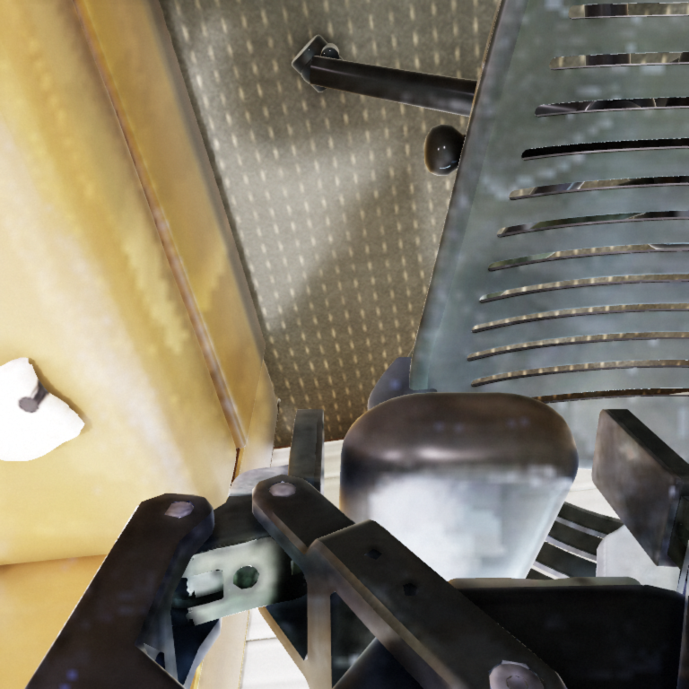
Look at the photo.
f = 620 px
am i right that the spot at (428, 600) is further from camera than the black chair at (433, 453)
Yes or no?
No
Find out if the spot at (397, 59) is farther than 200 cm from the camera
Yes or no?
No
